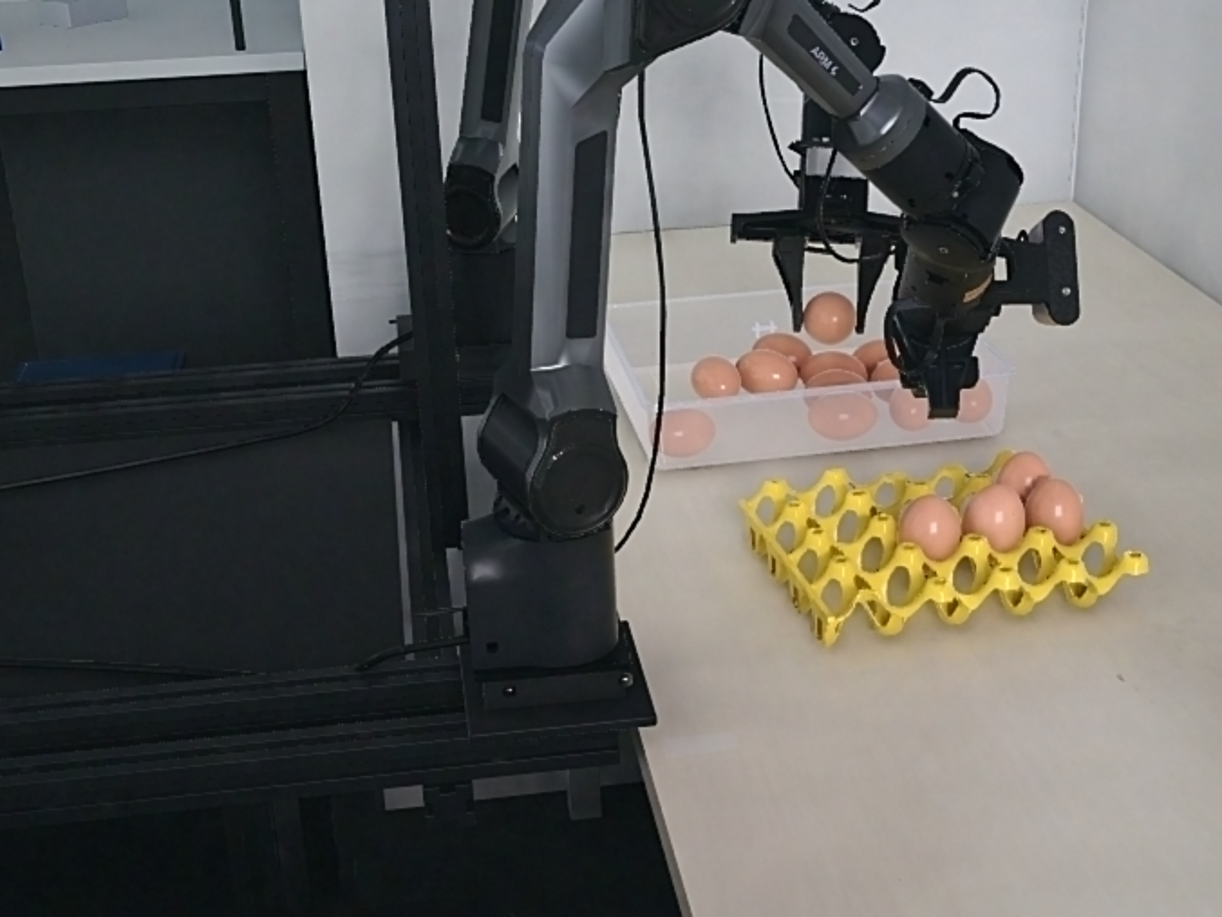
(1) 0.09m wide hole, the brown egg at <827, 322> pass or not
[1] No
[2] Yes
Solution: [2]
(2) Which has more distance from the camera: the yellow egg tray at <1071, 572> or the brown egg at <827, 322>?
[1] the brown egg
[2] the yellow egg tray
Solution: [1]
